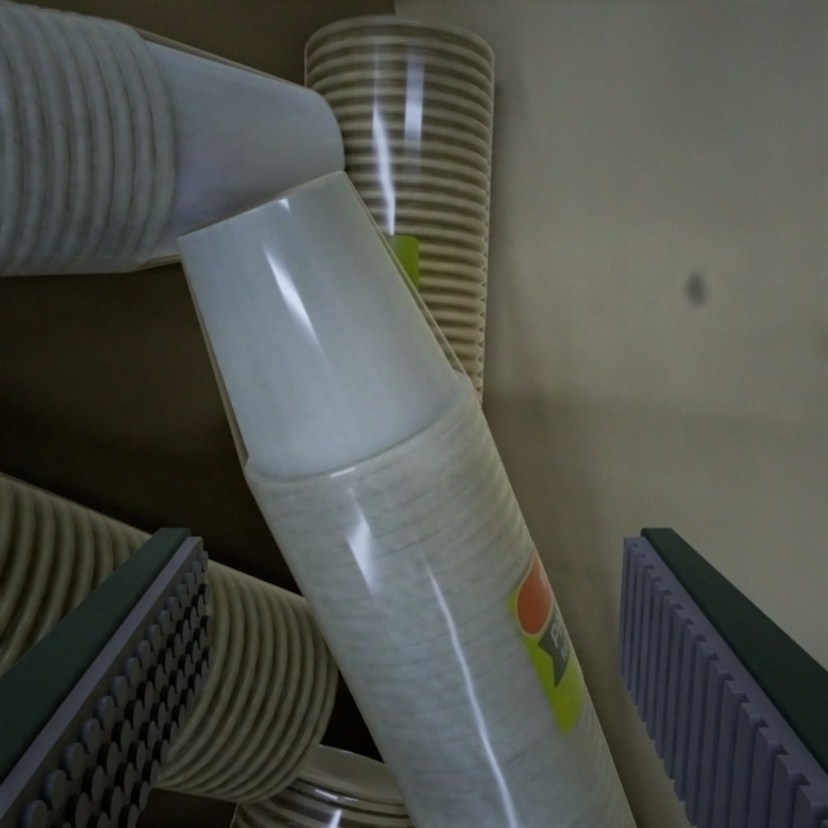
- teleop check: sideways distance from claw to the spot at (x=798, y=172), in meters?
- Right by 0.087 meters.
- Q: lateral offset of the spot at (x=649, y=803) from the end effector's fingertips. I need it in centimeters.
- Right by 7.2 centimeters.
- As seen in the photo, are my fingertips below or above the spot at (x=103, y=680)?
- Above.
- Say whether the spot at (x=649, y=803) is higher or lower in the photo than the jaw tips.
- Lower.
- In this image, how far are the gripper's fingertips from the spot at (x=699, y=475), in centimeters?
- 11.8 centimeters.
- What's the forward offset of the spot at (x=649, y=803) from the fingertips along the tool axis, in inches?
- 4.0 inches.
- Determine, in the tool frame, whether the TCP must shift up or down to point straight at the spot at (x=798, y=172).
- Up.
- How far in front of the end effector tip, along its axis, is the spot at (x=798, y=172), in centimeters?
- 7.4 centimeters.
